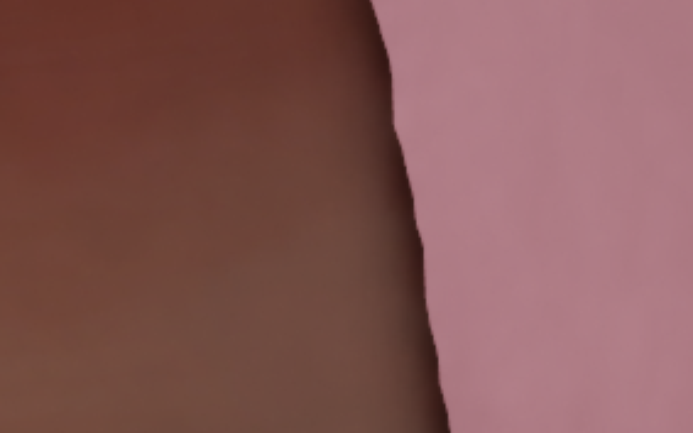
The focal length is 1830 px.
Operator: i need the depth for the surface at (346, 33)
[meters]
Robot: Approx. 0.234 m
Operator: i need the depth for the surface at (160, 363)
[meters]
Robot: Approx. 0.199 m
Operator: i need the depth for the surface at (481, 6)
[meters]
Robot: Approx. 0.226 m
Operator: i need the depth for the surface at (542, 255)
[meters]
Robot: Approx. 0.199 m
